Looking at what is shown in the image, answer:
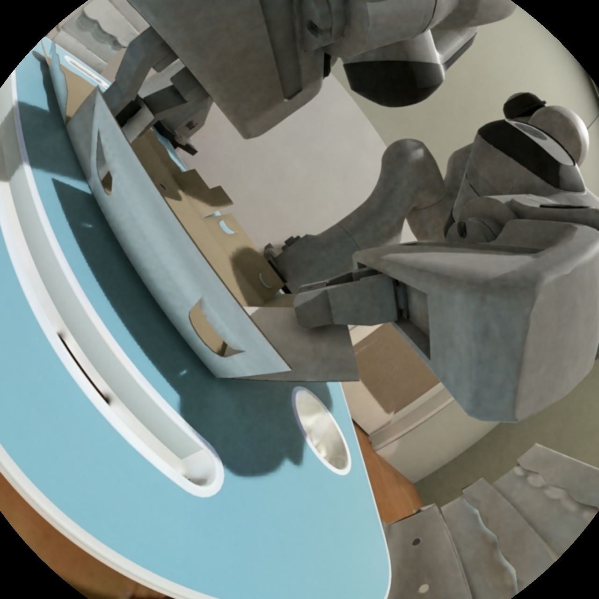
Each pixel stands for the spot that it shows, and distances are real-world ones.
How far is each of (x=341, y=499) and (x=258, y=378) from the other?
101 millimetres

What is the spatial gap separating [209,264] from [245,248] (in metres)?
0.238

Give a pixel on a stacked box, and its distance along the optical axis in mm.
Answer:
(471, 527), 136 mm

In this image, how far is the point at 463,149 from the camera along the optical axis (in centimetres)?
37.9

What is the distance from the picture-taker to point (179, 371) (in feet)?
0.296

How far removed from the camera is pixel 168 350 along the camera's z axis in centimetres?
9.2

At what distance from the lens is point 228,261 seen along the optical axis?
23.8 cm

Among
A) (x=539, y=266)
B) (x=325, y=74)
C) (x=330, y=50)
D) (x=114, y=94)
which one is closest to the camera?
(x=539, y=266)

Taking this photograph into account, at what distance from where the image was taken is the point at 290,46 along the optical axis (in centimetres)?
8.6

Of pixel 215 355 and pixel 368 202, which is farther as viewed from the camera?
pixel 368 202

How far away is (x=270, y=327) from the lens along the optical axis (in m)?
0.142

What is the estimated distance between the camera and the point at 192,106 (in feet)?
0.333

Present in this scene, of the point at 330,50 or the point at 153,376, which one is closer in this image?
the point at 153,376

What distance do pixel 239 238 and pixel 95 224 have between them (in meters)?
0.204

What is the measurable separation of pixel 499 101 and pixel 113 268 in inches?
56.85

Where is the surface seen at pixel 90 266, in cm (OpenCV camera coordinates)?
(-8.0, -1.3, 7.3)

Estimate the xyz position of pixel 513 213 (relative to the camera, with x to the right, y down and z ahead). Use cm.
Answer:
(10.9, -4.4, 9.1)

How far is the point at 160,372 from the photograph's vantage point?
8.0 cm
